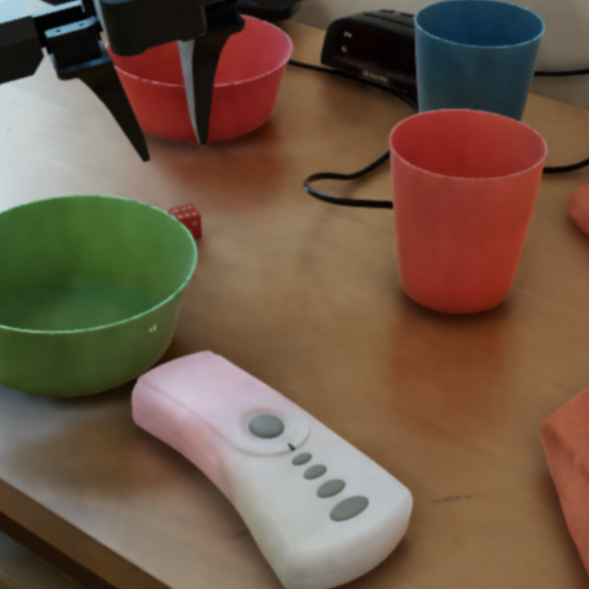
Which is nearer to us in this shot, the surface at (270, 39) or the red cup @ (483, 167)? red cup @ (483, 167)
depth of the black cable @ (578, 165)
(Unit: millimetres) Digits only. 757
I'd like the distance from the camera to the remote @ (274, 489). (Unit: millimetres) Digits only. 484
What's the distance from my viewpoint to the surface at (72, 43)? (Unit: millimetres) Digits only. 634
